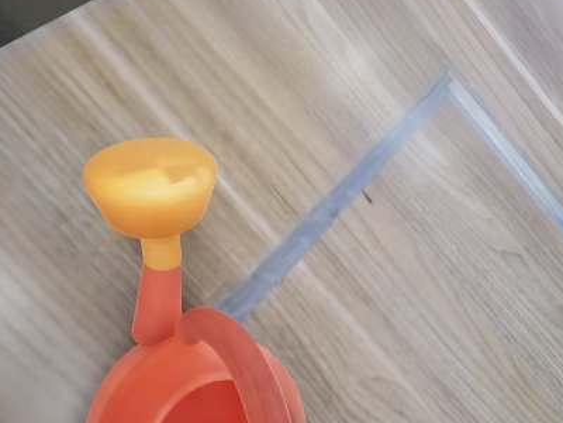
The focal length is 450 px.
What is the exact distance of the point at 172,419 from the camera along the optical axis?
10.31 inches

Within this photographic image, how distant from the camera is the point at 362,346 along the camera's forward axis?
12.90 inches

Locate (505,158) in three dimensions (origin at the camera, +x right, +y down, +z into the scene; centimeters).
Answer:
(21.8, -5.1, 43.6)

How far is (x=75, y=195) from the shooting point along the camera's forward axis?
27.2cm

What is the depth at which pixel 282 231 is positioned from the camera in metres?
0.322

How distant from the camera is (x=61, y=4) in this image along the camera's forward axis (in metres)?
1.175

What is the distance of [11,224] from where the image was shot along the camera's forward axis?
25.5 centimetres

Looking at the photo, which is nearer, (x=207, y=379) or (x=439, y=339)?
(x=207, y=379)

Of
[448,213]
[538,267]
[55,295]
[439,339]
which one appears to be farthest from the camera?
[538,267]

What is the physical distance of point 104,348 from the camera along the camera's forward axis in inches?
10.24

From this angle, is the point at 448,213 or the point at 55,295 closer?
the point at 55,295

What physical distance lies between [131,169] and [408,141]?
275 mm

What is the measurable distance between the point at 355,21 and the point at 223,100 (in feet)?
0.510

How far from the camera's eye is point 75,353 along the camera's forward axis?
0.254 m

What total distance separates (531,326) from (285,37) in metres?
0.329

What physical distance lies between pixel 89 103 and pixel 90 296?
0.400 ft

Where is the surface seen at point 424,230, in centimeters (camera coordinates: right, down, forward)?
(11.9, 1.6, 37.5)

